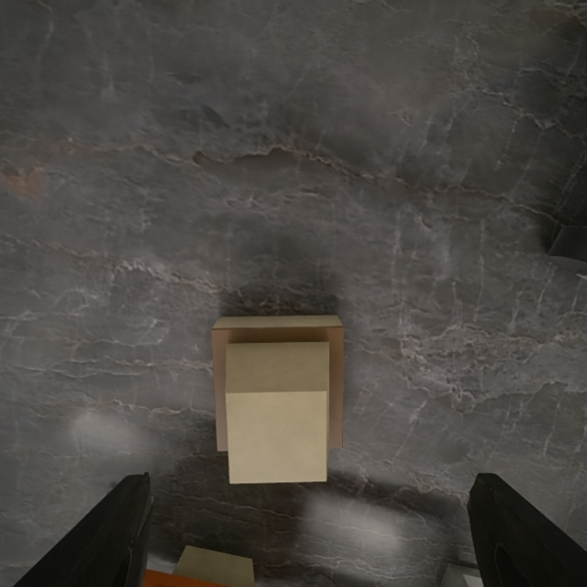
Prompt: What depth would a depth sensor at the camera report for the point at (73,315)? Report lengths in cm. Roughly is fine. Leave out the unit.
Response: 17

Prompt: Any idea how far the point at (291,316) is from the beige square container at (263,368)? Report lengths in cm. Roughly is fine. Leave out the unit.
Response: 4

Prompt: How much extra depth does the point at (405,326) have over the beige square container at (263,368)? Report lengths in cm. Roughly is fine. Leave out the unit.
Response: 4

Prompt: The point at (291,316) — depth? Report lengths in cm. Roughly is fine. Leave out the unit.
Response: 17

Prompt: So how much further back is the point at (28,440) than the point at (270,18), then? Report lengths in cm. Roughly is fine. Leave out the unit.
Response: 3

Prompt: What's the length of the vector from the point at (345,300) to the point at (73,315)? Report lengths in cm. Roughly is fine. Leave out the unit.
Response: 11

